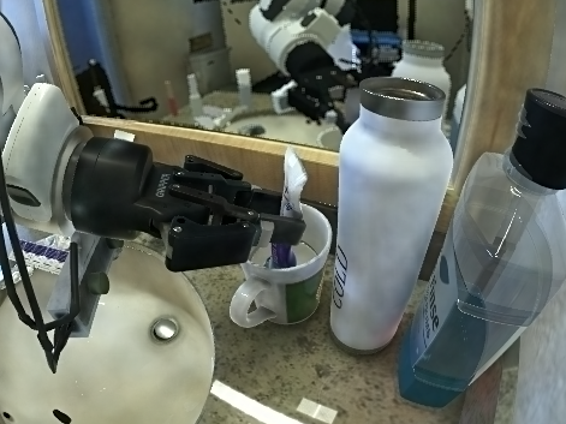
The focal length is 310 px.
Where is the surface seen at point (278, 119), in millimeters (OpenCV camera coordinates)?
(-5, -103, 331)

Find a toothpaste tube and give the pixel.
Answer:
(292, 178)

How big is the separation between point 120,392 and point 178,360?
111 millimetres

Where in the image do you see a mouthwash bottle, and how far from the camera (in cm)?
(526, 267), 11.1 cm

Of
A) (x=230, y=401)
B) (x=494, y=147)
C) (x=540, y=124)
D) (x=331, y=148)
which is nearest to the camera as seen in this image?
(x=540, y=124)

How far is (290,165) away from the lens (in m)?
0.23

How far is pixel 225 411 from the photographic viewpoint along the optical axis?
246mm

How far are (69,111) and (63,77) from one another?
1.684 feet

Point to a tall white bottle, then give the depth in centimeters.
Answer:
(376, 218), 17.4 centimeters

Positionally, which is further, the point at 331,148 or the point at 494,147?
the point at 331,148

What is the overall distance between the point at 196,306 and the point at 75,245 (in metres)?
0.32

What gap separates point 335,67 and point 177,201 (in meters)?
0.19

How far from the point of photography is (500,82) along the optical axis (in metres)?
0.19

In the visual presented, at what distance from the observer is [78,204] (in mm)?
171

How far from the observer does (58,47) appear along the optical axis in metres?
0.44

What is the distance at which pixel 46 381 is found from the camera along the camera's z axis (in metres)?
0.34

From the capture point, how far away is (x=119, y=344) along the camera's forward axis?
1.471 feet

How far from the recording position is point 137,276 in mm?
508

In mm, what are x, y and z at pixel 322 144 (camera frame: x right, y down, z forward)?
(43, -73, 324)

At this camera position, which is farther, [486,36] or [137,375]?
[137,375]
